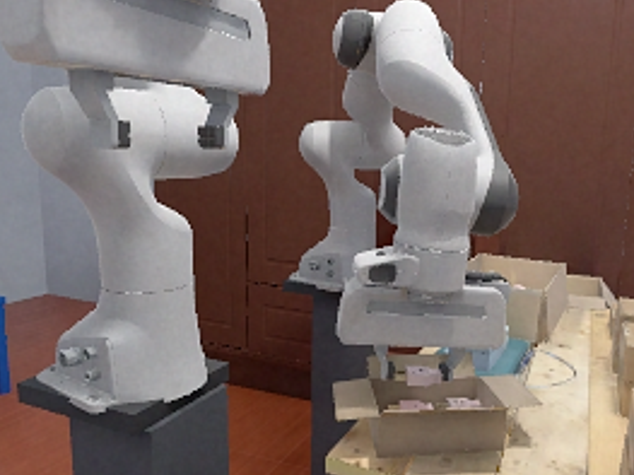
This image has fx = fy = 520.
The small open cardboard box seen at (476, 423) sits fifty-eight centimetres from the camera.
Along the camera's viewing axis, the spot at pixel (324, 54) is one hundred sixty-eight centimetres out.
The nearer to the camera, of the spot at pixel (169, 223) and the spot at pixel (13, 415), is the spot at pixel (169, 223).
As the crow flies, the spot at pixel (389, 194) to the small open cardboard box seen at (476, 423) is twenty-nine centimetres.
